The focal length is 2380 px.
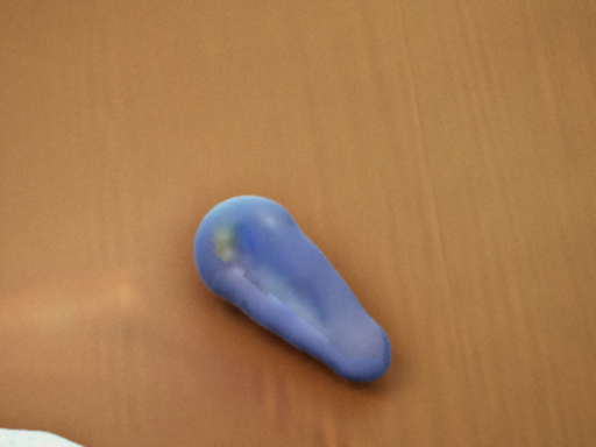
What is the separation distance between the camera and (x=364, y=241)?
63.4 centimetres

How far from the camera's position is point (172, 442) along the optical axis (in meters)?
0.595

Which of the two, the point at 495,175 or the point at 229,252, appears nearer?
the point at 229,252

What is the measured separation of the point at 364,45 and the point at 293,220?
82 millimetres

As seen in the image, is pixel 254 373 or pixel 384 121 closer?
pixel 254 373

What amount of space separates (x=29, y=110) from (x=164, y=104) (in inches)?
1.46

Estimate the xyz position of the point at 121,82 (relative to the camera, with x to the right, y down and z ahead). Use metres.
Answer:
(-0.049, -0.039, 0.661)

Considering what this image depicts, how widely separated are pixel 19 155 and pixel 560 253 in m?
0.148

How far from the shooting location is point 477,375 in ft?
2.006

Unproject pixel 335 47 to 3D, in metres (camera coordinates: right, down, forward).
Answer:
(0.011, -0.050, 0.673)

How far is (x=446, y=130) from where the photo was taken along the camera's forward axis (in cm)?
65.8

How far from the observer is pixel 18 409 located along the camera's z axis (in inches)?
23.54

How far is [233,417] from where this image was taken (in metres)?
0.600

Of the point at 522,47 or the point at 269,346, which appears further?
the point at 522,47

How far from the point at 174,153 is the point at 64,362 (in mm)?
73

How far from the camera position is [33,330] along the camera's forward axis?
24.09 inches

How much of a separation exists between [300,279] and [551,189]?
8.7 cm

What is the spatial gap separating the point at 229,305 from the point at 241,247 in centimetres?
2.5

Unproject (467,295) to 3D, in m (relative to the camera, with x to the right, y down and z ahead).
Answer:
(0.045, 0.019, 0.626)

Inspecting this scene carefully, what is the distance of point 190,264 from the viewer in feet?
2.056

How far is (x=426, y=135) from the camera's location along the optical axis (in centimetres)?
65.6
